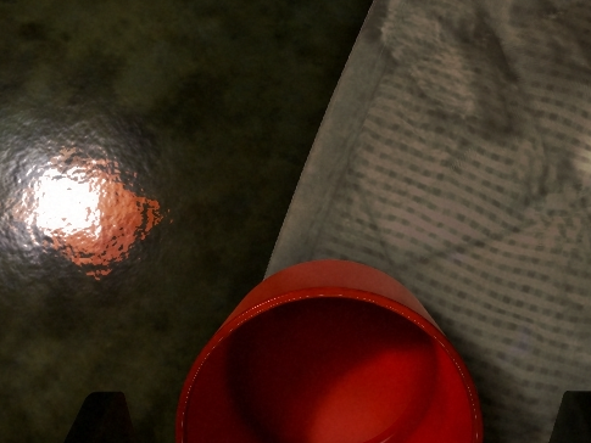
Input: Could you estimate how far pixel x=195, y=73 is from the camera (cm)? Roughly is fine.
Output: Approx. 16 centimetres
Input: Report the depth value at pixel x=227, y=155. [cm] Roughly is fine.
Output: Approx. 16 centimetres
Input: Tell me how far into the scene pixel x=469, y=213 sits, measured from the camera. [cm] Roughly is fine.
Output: Approx. 14 centimetres
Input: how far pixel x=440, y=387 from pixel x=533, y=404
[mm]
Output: Approx. 30 millimetres
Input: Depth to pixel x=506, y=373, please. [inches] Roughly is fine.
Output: Approx. 5 inches
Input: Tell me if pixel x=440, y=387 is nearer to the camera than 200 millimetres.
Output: Yes
